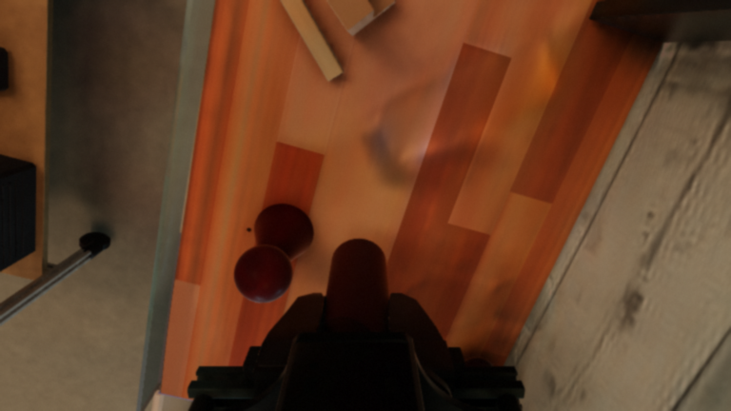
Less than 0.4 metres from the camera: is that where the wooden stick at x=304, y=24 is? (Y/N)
Y
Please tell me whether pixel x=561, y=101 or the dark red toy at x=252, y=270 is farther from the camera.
pixel x=561, y=101
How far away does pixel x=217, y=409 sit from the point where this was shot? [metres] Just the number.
0.125
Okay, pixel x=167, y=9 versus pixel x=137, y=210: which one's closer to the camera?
pixel x=167, y=9
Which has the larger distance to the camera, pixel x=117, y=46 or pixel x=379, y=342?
pixel x=117, y=46
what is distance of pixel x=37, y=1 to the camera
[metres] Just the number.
0.562
